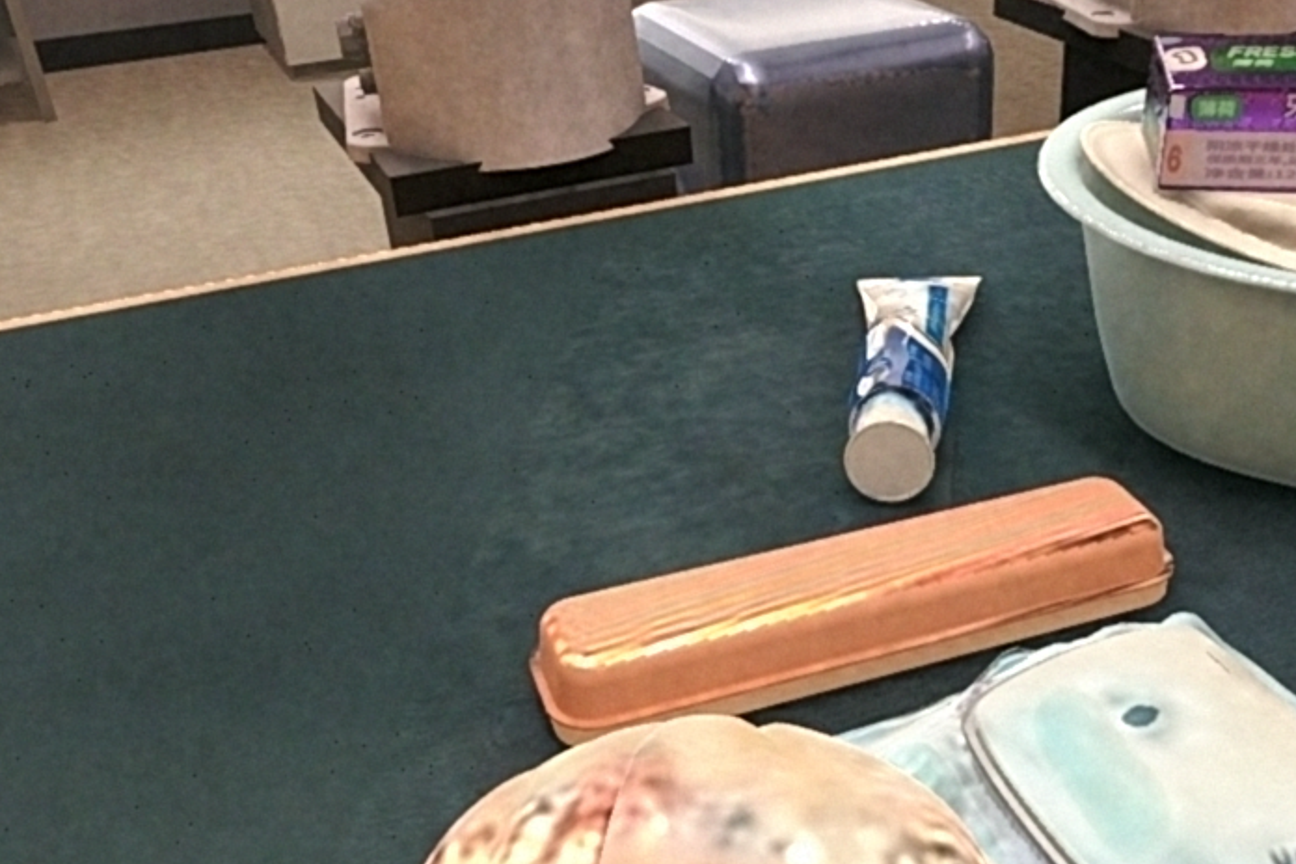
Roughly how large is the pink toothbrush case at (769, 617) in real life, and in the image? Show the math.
True span ≈ 19.6 cm
Edges: (533, 677), (1157, 521)
Span in the image = √((1157 − 533)² + (677 − 521)²) = 643 px
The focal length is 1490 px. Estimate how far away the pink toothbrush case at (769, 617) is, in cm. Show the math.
Depth = focal length × true span ÷ span in the image = 1490 × 19.6 ÷ 643 = 45.4 cm
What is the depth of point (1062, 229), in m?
0.752
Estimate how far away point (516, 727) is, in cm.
43.3
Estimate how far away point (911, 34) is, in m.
0.975
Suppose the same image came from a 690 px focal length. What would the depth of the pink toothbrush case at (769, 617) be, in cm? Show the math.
Depth = focal length × true span ÷ span in the image = 690 × 19.6 ÷ 643 = 21.0 cm
